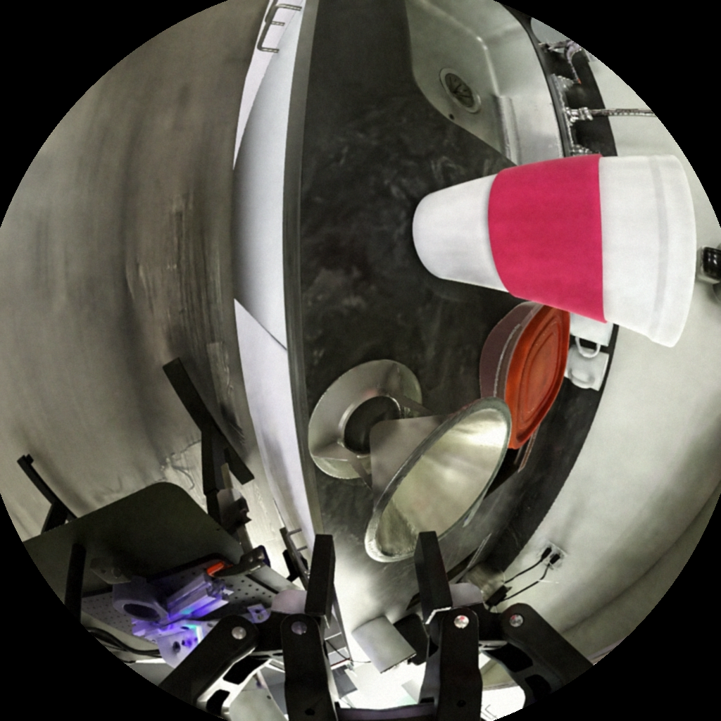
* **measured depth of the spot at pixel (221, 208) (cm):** 73.6
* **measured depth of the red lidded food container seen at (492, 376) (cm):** 22.1
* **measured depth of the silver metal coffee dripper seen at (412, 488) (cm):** 16.2
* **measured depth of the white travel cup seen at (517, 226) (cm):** 9.2
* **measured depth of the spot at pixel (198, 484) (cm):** 96.3
